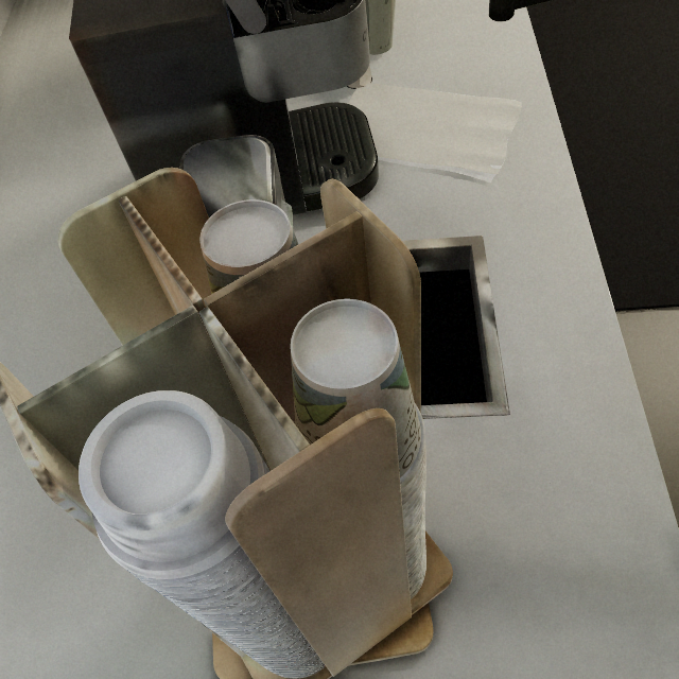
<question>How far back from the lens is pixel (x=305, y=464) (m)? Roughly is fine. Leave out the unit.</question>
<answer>0.32</answer>
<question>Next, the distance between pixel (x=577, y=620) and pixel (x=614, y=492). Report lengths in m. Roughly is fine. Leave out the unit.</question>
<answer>0.15</answer>
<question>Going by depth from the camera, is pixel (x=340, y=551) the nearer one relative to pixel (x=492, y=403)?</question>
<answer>yes</answer>
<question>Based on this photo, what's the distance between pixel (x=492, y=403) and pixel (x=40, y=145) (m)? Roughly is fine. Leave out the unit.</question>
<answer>0.89</answer>
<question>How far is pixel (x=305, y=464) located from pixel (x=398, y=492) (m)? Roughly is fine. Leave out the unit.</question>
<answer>0.12</answer>
